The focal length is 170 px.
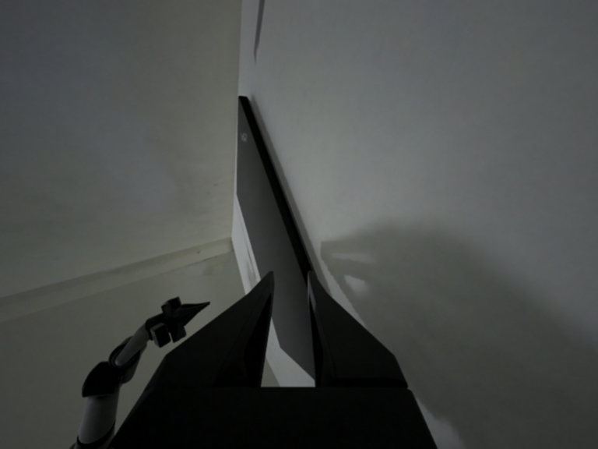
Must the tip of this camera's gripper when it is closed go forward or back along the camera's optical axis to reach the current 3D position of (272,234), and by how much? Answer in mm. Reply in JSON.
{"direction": "forward", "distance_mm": 66}

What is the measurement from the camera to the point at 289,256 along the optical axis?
0.159 meters

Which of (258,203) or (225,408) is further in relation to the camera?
(258,203)

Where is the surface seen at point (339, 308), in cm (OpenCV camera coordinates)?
(1.8, 3.6, 7.5)

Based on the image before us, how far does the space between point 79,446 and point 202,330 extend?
2.484ft

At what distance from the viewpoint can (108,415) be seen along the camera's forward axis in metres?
0.420

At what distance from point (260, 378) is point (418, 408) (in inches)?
3.03

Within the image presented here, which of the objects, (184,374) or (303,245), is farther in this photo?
(303,245)

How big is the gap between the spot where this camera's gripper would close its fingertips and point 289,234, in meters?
0.039

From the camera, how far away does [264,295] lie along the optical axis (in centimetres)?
9.3

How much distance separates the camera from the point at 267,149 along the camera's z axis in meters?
0.184

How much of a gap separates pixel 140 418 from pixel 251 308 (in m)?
0.040

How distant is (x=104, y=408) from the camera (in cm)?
40.8

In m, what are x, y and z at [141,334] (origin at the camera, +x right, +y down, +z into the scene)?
(-0.389, 0.270, 0.429)

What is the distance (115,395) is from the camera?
42.4cm

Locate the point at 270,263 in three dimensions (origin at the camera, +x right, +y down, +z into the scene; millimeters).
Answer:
(-38, 52, 231)

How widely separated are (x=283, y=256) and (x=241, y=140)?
0.545ft

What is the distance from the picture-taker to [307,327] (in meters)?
0.156

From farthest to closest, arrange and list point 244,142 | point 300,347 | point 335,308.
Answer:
point 244,142
point 300,347
point 335,308

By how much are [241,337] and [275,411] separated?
0.085 feet

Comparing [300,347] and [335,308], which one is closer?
[335,308]

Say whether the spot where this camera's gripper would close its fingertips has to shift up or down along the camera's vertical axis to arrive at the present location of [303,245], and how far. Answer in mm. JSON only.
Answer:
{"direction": "up", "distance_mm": 20}

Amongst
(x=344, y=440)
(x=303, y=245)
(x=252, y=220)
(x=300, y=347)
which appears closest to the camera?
(x=344, y=440)

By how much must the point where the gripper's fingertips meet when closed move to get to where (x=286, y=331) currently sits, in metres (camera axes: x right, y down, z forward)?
(-0.010, 0.102, 0.102)

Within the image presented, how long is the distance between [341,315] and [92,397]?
0.693 meters

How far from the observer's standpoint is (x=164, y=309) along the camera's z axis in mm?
451

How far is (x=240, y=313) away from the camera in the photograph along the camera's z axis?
0.235ft
